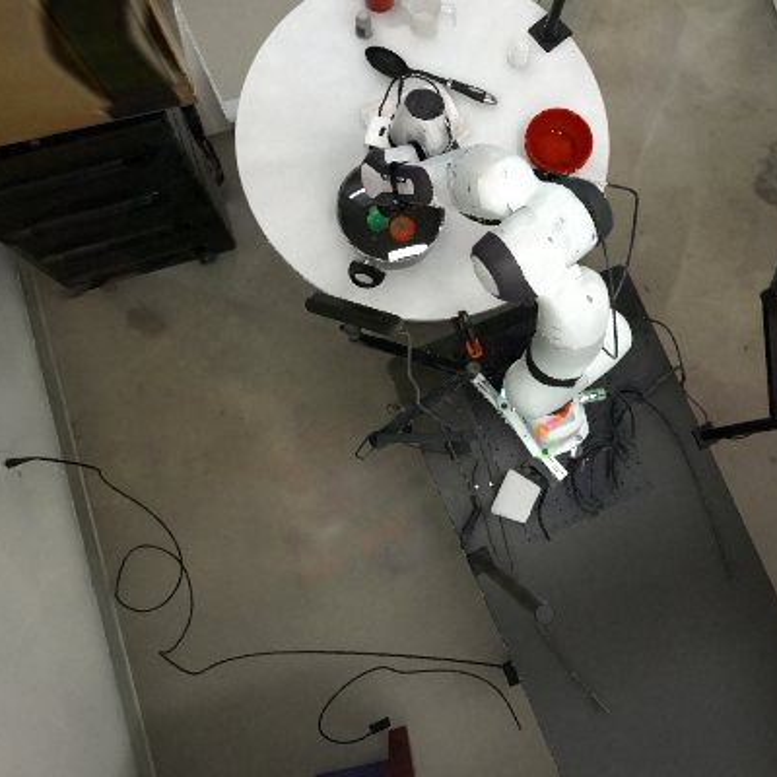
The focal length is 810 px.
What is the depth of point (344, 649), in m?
2.52
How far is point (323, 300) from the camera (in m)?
1.43
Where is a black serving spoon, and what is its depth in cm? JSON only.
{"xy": [383, 59], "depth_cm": 198.6}
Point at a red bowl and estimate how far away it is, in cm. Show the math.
Pixel: (568, 150)
Endpoints: (524, 139), (591, 139)
Span in the image = 591 - 524 = 67 px
Actual span: about 16.1 cm
Distance from the camera = focal length * actual span / span in the image = 810 * 16.1 / 67 = 194.6 cm
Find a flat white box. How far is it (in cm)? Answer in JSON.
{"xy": [521, 496], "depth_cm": 176.4}
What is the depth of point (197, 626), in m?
2.50
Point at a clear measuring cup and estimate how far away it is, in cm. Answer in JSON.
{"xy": [426, 26], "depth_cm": 195.2}
